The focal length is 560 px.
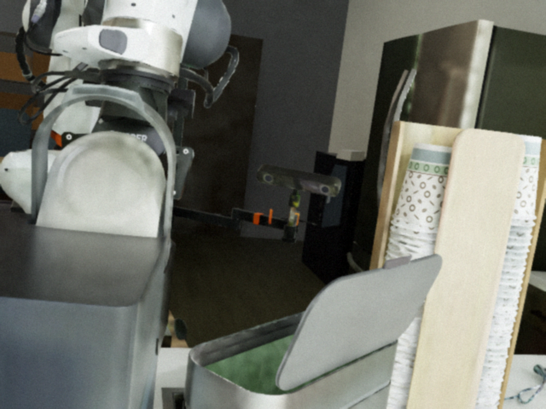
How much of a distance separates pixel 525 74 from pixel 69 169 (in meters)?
1.984

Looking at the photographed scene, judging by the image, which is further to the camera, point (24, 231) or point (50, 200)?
point (50, 200)

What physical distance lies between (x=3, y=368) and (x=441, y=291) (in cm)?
60.4

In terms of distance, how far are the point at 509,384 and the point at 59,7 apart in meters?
1.078

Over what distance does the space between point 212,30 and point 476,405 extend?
645 mm

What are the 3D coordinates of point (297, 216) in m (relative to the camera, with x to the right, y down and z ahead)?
(0.057, 0.029, 1.307)

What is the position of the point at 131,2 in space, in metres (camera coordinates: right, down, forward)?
(-0.147, -0.209, 0.576)

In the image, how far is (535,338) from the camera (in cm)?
208.2

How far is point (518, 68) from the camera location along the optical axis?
2063 millimetres

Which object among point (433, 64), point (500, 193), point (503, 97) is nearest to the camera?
point (500, 193)

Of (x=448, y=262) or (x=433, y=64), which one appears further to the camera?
(x=433, y=64)

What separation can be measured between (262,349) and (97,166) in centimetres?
26.5

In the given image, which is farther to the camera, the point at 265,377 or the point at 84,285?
the point at 265,377

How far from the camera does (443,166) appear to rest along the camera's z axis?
2.556 feet

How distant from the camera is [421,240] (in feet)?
2.582

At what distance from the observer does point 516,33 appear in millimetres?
2036

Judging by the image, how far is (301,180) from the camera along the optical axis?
112.4cm

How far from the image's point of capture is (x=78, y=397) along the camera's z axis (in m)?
0.322

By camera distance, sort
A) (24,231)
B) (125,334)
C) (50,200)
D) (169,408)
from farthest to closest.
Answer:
(169,408)
(50,200)
(24,231)
(125,334)

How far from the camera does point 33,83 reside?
24.56 inches

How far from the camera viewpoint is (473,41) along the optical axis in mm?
2025

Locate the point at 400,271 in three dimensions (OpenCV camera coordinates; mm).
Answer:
(118, 62, 513)

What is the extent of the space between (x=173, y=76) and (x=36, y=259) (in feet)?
0.947
